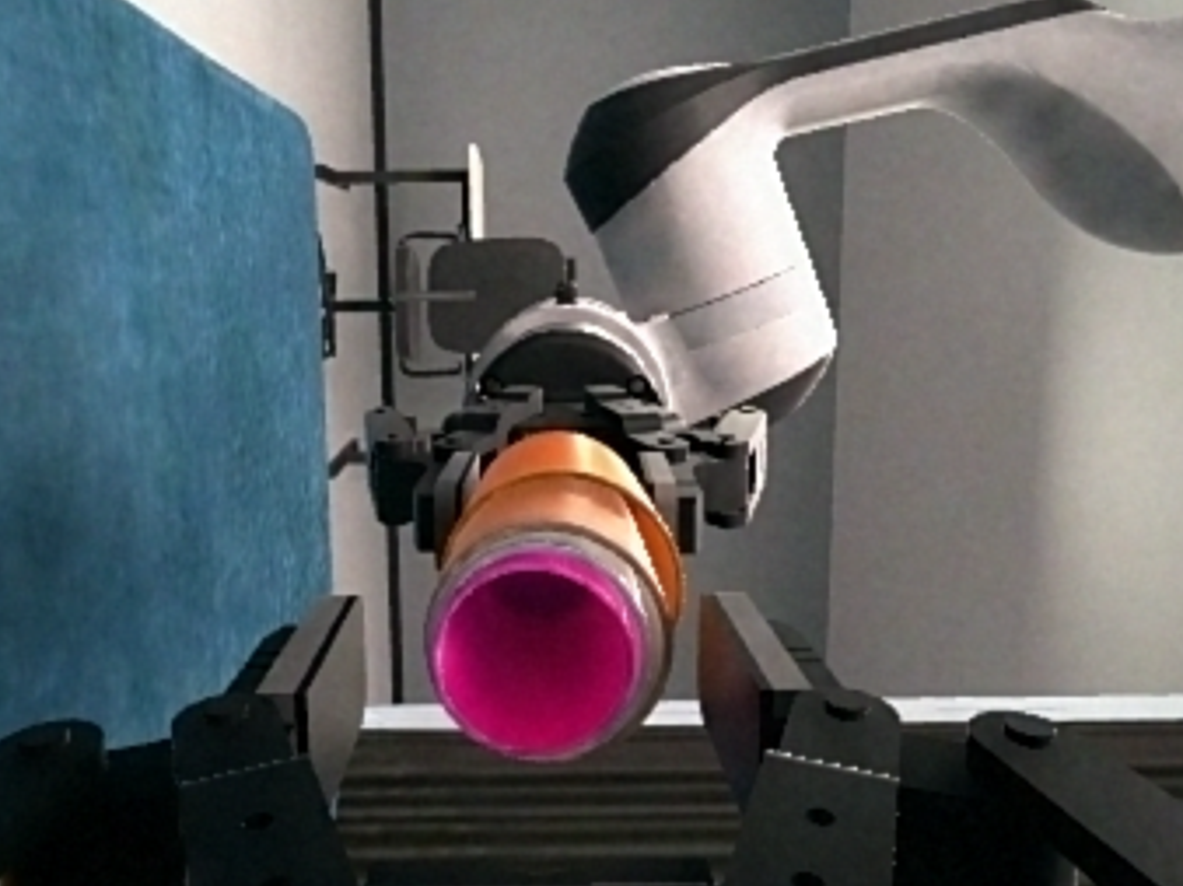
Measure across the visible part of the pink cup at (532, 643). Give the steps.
Physical span ≈ 3.3 cm
Opposite edges: (532, 553), (532, 755)
Span in pixels = 755 − 553 = 202 px
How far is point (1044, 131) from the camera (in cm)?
41.2
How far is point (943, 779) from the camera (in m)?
0.099
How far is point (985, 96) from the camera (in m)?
0.415
